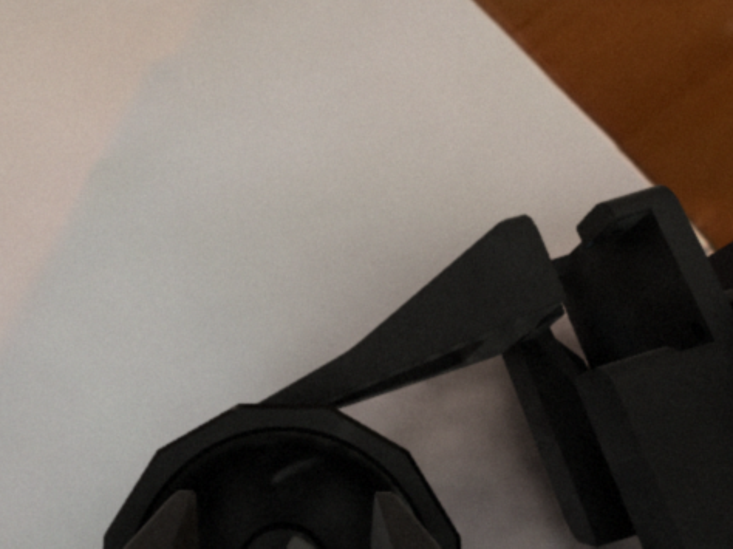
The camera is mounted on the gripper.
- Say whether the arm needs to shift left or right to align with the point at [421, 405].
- Right, as far as I can tell.
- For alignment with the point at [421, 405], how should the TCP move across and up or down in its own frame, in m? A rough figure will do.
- Move 0.04 m right and 0.05 m down.
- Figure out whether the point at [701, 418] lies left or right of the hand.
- It's right for the point at [701, 418].
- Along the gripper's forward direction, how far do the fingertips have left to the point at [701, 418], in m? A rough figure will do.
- Roughly 0.02 m ahead of the tips.
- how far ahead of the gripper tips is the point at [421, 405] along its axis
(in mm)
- 97 mm more.
